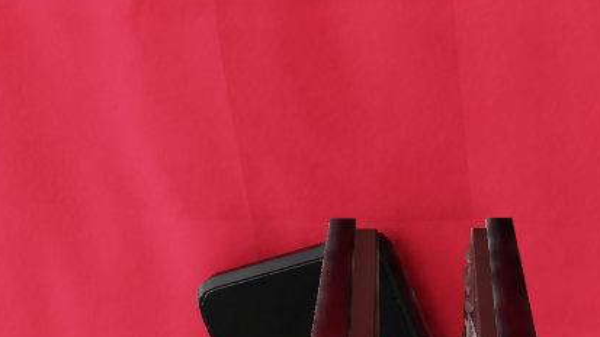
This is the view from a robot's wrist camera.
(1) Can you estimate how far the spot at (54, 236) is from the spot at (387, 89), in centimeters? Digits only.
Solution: 13.5
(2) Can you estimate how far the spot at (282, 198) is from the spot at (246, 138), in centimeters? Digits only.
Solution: 2.2
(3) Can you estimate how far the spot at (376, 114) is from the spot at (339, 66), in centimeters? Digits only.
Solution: 1.8
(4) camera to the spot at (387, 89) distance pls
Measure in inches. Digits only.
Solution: 11.2
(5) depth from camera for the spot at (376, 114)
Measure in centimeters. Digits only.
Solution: 29.0
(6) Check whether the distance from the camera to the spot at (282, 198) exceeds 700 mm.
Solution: no
